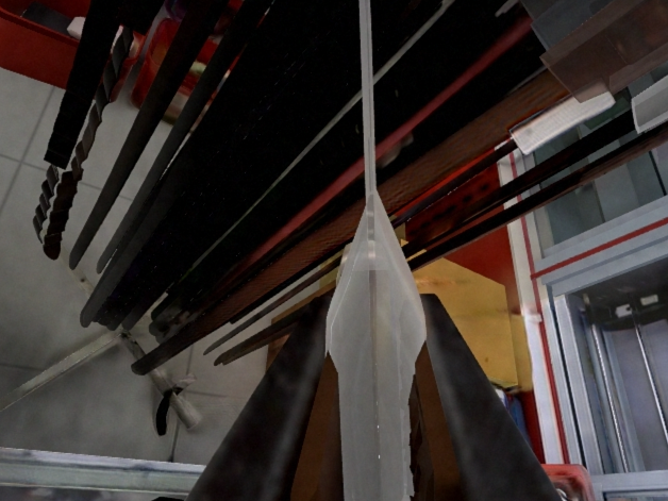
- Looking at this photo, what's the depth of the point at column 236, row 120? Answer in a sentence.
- The camera depth at the point at column 236, row 120 is 469 mm.
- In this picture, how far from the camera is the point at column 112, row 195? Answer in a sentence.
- From where the picture was taken, the point at column 112, row 195 is about 884 mm away.
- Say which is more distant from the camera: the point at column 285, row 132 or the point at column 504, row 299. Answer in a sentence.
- Out of the point at column 285, row 132 and the point at column 504, row 299, the one further from the camera is the point at column 504, row 299.
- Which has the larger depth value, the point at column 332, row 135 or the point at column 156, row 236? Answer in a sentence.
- Between the point at column 332, row 135 and the point at column 156, row 236, the greater distance from the camera belongs to the point at column 156, row 236.
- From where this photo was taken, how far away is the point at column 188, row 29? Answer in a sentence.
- The camera is separated from the point at column 188, row 29 by 598 mm.
